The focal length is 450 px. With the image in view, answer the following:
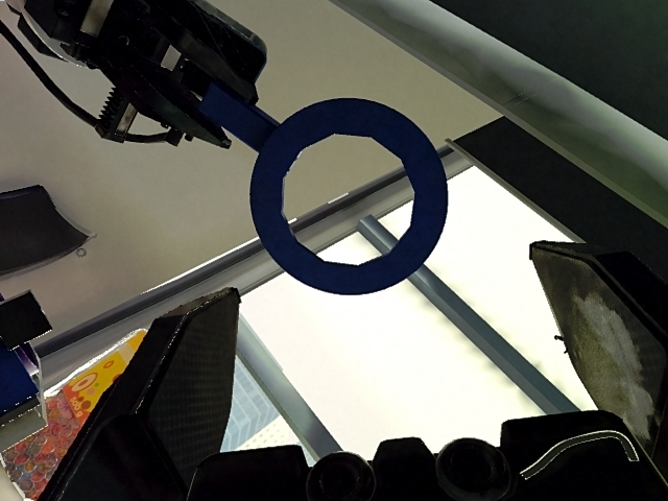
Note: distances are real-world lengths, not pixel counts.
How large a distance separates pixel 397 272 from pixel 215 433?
9.0cm

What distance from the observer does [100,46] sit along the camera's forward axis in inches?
7.23

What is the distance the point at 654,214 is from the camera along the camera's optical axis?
5.524ft

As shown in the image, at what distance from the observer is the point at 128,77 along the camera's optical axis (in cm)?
17.4

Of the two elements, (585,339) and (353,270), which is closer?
(585,339)

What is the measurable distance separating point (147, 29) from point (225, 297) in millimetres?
152

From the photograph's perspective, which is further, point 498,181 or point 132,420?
point 498,181

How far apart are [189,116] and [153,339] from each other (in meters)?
0.108

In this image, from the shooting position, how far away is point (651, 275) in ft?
0.238

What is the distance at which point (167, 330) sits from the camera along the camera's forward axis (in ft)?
0.279

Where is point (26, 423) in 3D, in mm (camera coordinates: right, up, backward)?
(-159, -90, -233)

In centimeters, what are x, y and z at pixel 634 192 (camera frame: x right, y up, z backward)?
(115.5, 22.3, -172.6)

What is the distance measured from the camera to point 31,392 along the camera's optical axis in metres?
0.230

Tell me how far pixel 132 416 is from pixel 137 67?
0.150 meters

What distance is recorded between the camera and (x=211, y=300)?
0.340ft

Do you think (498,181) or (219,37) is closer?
(219,37)

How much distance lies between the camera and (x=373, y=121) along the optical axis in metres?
0.148

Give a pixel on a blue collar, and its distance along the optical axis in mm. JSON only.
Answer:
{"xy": [270, 215], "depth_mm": 162}
